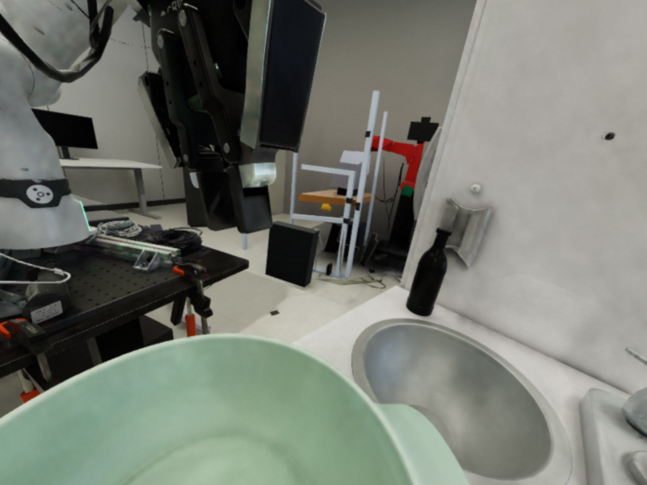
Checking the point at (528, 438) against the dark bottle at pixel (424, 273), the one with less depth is the point at (528, 438).
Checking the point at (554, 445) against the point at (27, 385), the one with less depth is the point at (554, 445).
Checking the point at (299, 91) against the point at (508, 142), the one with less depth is the point at (299, 91).
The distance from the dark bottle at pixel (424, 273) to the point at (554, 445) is 6.5 inches.
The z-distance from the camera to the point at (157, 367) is 3.8 inches.
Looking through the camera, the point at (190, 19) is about 4.6 inches away.
